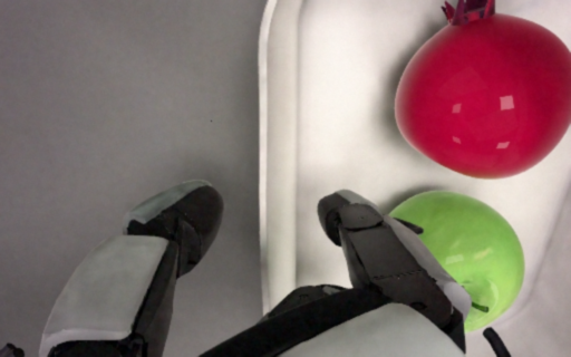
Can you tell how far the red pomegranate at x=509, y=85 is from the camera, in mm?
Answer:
about 155 mm
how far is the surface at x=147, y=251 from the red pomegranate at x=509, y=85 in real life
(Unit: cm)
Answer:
about 14.6 cm
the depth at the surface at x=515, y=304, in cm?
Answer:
about 30.5 cm
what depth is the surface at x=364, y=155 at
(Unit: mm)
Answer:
about 248 mm
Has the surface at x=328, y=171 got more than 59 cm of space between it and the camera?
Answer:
no
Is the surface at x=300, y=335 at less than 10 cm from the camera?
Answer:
yes
